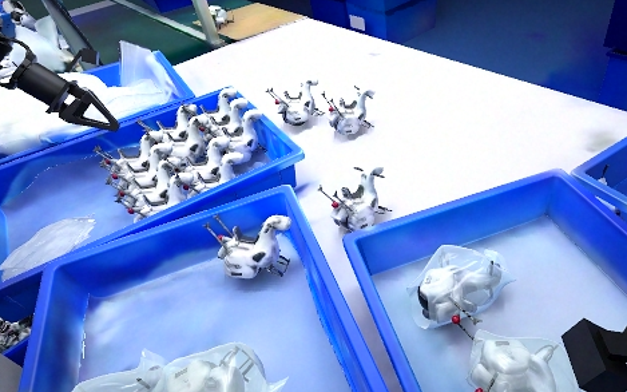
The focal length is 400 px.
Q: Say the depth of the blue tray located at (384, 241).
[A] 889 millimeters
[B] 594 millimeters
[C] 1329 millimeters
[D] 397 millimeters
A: [B]
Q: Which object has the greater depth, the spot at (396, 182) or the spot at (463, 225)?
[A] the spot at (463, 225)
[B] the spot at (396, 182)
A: [B]
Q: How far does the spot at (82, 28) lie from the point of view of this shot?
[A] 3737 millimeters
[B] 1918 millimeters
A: [B]
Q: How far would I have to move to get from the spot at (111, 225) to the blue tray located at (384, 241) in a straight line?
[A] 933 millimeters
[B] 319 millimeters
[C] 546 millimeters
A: [C]
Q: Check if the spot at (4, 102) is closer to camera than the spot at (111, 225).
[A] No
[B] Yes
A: [A]
